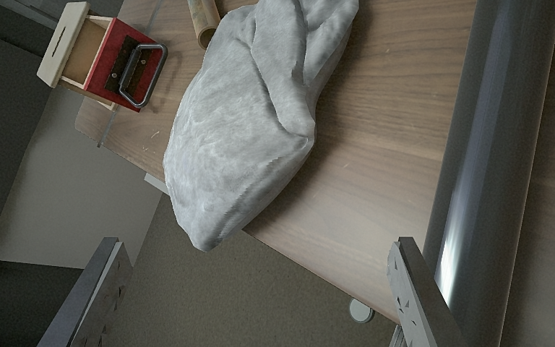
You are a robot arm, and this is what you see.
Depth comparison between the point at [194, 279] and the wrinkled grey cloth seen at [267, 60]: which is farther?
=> the point at [194, 279]
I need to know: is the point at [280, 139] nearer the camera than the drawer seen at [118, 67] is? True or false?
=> true
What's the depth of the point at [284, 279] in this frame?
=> ~143.4 centimetres
